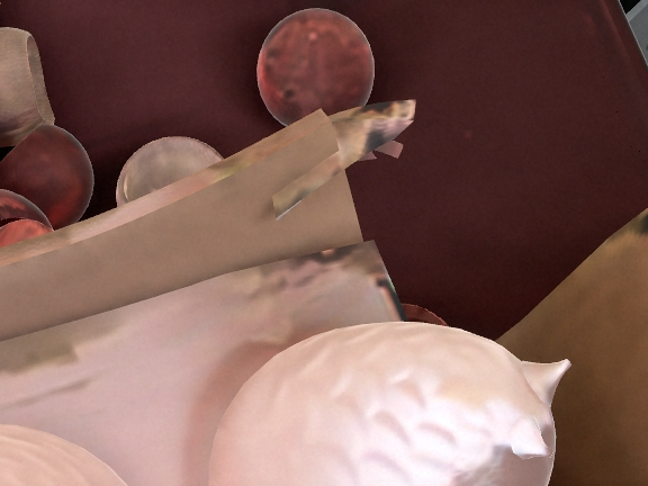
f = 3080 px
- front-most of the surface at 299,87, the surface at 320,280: the surface at 320,280
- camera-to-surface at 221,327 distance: 62.1 cm
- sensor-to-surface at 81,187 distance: 79.7 cm
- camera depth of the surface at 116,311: 61.9 cm
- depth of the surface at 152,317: 61.9 cm
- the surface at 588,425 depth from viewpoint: 69.1 cm
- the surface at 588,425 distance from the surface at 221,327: 10.9 cm
